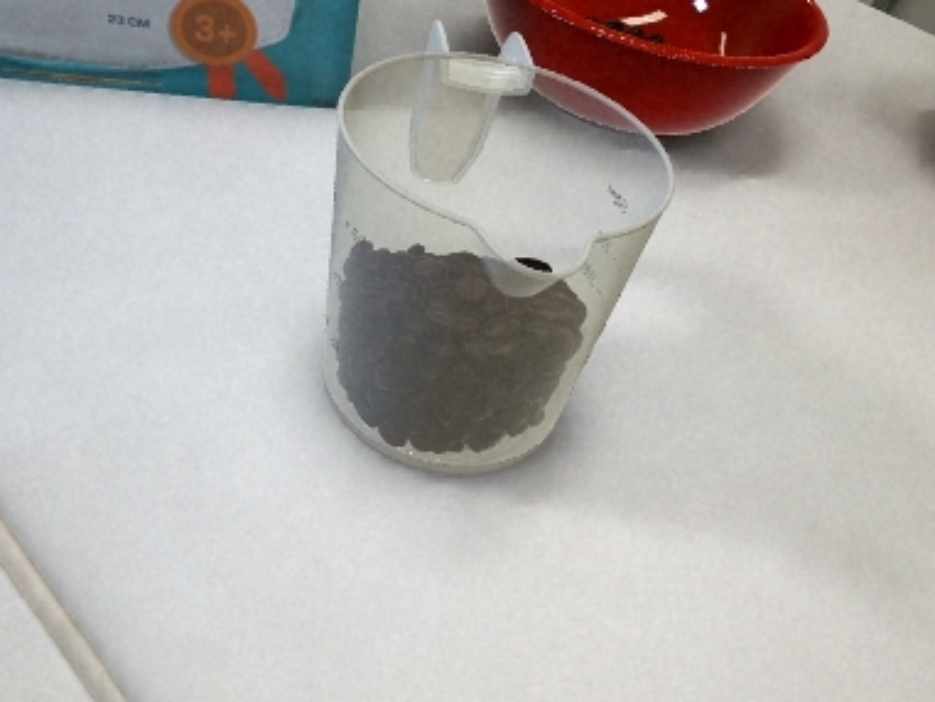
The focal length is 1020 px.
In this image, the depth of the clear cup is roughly 30 cm.
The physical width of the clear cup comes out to 7 cm.
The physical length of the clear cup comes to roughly 11 cm.
